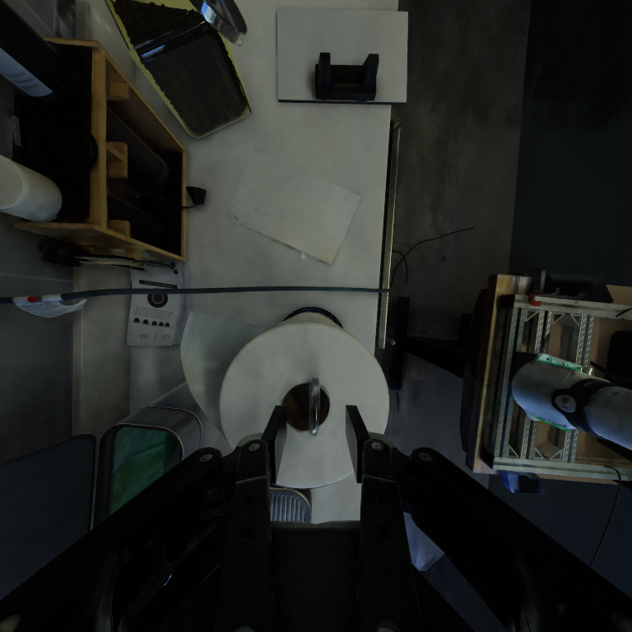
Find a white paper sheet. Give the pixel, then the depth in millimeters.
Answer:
(268, 183), 469 millimeters

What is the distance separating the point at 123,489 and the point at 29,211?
411 mm

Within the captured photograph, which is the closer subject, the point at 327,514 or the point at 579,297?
the point at 327,514

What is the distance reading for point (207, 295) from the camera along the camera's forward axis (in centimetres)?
47.8

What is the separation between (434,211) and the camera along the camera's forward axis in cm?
134.0

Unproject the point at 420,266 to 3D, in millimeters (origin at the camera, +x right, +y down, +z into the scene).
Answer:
(714, -339, 1354)

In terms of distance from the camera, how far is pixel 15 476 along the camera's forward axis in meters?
0.212

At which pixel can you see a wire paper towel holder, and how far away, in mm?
[314,416], 136 mm

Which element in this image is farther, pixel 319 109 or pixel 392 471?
pixel 319 109

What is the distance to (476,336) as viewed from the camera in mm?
650

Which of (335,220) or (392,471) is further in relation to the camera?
(335,220)

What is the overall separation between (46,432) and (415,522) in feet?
1.922

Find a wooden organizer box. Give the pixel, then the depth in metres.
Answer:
(93, 99), 0.275 metres

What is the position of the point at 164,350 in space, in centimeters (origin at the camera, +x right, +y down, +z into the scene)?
(-36.6, 8.5, 48.2)

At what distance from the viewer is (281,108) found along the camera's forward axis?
1.520 feet

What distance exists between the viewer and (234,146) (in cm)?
46.5

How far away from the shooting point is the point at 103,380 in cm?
42.1

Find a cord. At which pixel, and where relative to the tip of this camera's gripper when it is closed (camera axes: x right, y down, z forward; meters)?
[79,295], offset (-0.313, -0.096, 0.129)

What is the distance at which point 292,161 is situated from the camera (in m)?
0.469

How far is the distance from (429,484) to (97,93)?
1.791 ft

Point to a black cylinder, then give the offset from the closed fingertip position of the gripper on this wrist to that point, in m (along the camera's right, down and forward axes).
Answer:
[21,50], offset (-0.332, -0.369, 0.090)

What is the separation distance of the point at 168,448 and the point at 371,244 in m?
0.628
